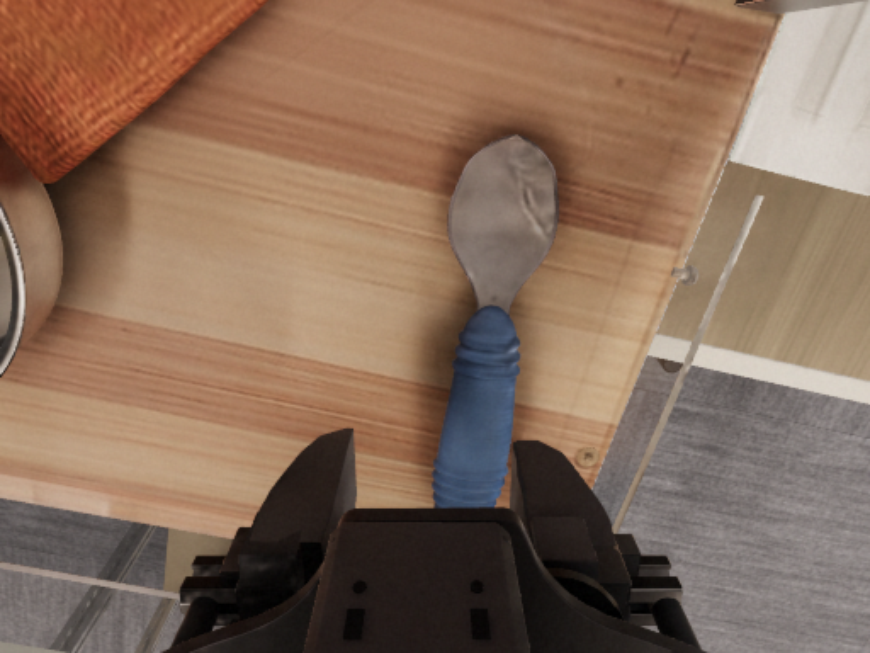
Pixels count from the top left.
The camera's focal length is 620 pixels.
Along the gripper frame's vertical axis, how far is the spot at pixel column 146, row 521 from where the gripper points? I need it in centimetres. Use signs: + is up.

-4.8

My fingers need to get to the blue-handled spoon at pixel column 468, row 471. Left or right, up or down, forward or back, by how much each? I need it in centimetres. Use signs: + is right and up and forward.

(1.1, -1.6, 2.2)

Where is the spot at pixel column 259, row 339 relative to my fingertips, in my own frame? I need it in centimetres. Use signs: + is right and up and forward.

(-5.3, 2.2, 3.7)

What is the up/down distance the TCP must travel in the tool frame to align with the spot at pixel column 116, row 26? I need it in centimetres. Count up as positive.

10.8

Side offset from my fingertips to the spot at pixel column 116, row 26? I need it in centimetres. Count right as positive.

-7.5

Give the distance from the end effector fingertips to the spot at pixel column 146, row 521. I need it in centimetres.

11.7

